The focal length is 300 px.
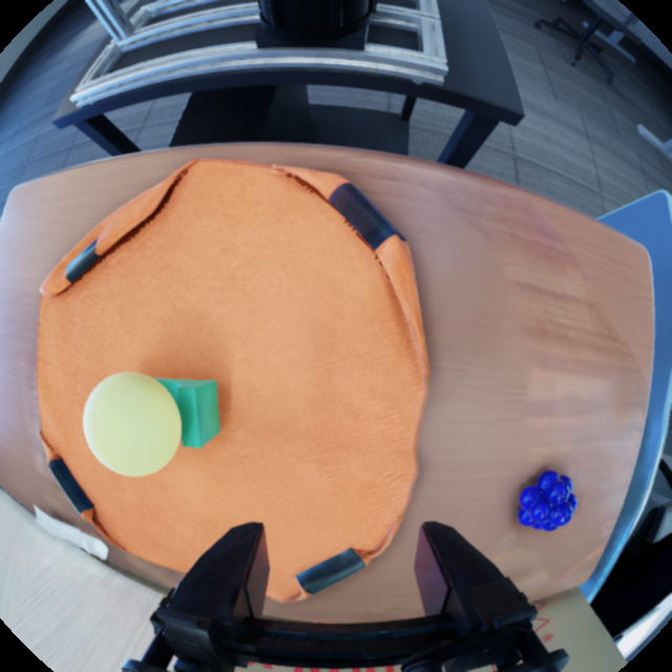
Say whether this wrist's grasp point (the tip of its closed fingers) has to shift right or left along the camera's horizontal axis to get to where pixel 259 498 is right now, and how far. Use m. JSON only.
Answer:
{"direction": "left", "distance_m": 0.049}

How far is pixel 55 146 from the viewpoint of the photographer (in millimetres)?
867

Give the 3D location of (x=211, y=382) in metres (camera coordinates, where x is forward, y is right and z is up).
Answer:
(0.152, -0.067, -0.025)

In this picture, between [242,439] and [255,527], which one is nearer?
[255,527]

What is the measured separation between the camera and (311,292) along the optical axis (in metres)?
0.162

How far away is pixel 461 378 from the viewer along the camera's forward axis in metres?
0.163

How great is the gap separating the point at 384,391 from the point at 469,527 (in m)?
0.119

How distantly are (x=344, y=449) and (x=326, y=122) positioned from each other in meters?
0.876

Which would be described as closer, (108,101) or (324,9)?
(324,9)

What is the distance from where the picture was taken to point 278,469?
0.528 feet

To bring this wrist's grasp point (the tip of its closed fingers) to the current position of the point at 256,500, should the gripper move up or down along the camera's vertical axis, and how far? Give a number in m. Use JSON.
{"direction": "down", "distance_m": 0.025}

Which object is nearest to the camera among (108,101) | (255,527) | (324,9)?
(255,527)

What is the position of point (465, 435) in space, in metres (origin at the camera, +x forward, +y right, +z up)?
(0.163, 0.078, -0.059)

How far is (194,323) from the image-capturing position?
0.162m

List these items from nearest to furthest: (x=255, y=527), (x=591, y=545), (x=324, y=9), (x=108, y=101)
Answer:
(x=255, y=527)
(x=324, y=9)
(x=591, y=545)
(x=108, y=101)

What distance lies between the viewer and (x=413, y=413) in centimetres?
16.1

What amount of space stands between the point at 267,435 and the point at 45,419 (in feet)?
0.666

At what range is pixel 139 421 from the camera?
0.100 metres

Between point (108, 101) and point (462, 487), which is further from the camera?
point (108, 101)

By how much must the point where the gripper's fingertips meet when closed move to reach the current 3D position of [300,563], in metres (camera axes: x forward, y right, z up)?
(0.072, -0.026, -0.076)

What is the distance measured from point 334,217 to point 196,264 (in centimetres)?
8.5

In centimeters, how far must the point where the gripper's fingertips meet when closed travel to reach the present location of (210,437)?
9.1

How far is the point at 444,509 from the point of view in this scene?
0.534 feet

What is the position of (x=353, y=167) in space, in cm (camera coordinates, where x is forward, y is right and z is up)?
(16.4, 1.0, 10.2)

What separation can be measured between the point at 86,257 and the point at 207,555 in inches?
7.70

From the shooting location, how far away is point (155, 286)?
162mm

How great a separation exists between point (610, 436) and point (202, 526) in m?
0.315
